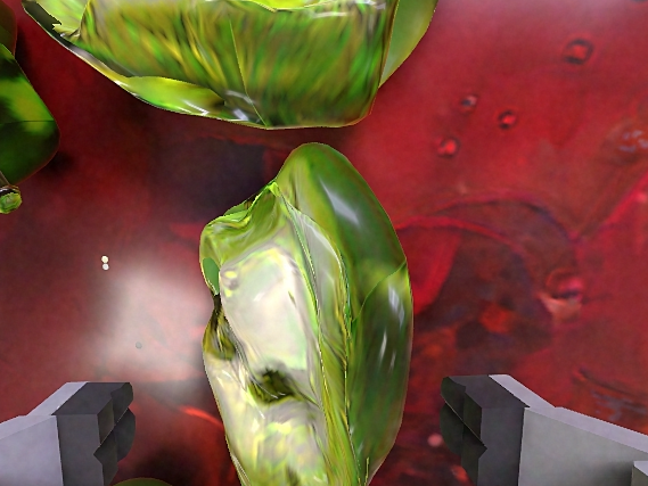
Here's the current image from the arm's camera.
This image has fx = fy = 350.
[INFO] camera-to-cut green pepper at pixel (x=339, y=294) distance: 0.08 m
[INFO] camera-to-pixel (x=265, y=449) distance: 0.10 m
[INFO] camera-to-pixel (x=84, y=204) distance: 0.14 m
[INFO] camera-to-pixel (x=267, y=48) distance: 0.08 m
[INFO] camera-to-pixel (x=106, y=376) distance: 0.14 m
